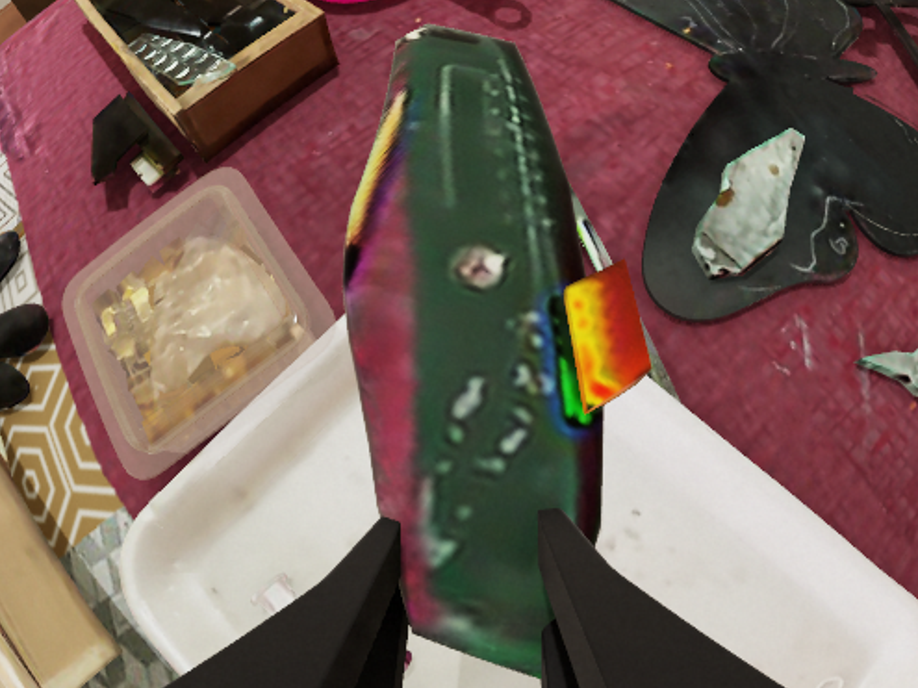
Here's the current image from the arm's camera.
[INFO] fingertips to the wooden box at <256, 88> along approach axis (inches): 8
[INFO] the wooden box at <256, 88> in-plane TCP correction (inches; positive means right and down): (-5, -3)
